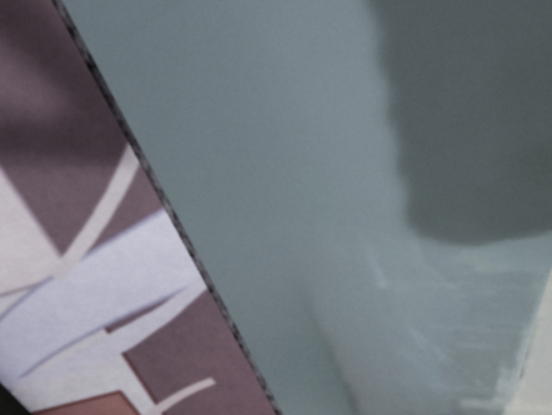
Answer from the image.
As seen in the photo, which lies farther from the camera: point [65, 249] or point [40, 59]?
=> Point [65, 249].
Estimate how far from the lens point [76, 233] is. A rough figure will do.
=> 7 inches.
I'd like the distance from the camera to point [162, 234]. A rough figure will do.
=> 7 inches.
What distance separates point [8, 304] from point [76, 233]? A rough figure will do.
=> 1 inch.
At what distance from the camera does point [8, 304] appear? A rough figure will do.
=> 7 inches.
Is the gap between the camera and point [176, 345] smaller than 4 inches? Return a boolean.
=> False
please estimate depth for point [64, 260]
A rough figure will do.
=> 7 inches.
